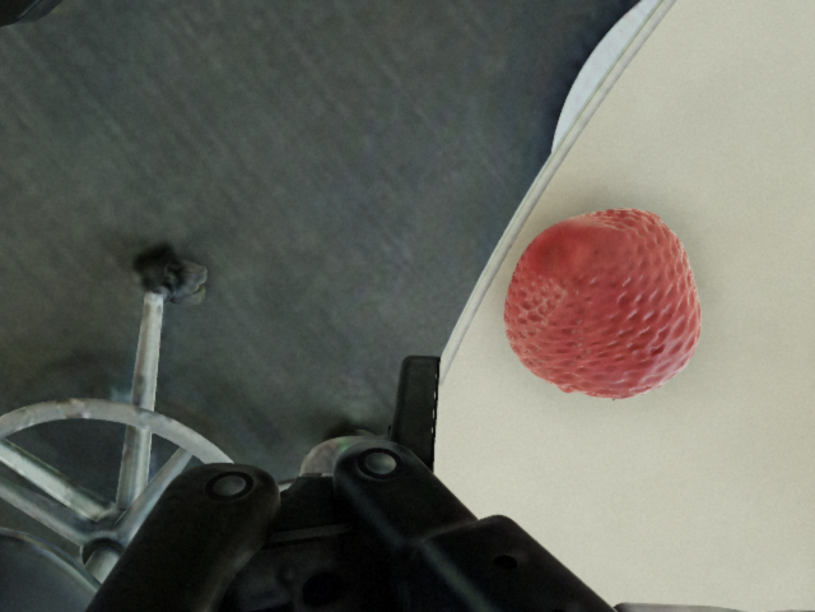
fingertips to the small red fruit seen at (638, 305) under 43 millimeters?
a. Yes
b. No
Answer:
a.
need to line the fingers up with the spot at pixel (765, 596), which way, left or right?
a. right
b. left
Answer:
a.
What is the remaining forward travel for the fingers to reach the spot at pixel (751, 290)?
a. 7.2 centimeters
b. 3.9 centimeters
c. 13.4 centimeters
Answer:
a.
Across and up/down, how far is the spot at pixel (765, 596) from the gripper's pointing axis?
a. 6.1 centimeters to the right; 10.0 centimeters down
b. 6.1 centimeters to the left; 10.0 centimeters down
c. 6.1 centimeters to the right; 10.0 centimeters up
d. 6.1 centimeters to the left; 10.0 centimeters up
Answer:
a.
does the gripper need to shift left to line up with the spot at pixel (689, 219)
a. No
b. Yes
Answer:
a.
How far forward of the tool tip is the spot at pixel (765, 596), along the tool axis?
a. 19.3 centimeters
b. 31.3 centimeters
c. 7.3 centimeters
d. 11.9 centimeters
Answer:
c.
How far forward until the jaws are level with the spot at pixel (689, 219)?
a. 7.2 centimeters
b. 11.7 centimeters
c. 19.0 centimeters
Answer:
a.
